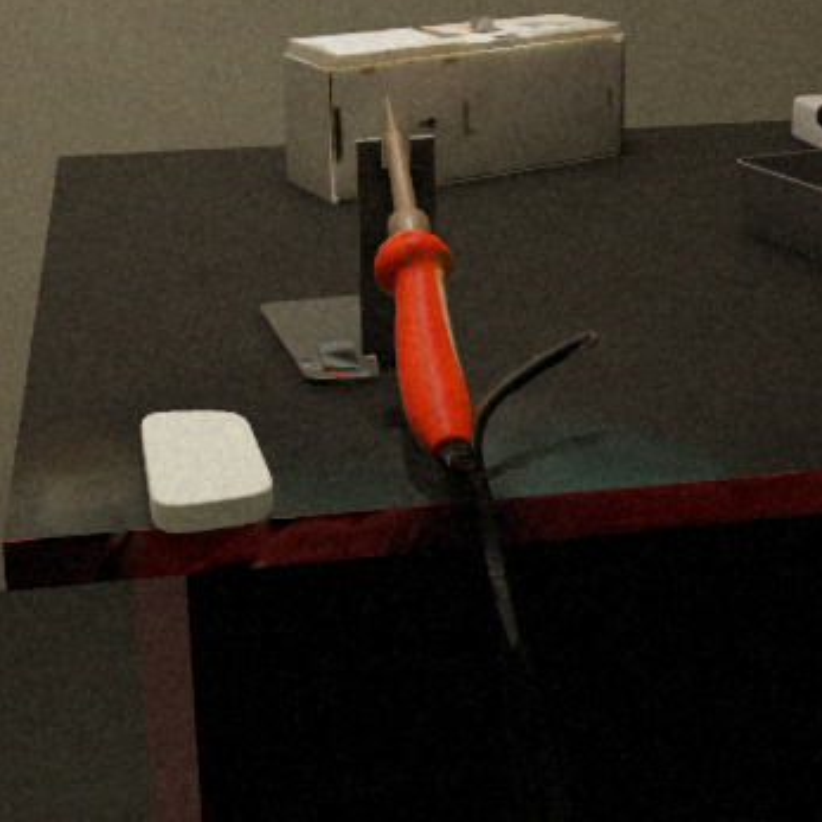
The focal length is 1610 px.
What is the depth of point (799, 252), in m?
0.824
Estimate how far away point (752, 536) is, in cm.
122.4
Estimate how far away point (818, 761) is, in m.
1.289
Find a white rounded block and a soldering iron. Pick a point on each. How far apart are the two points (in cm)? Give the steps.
White rounded block: pixel (209, 453), depth ≈ 55.2 cm
Soldering iron: pixel (399, 264), depth ≈ 59.3 cm
Gap in the image plane ≈ 9.2 cm
Depth gap = 59.3 - 55.2 = 4.1 cm
Straight-line distance = √(gap in the image plane² + depth gap²) = √(9.2² + 4.1²) = 10.1 cm
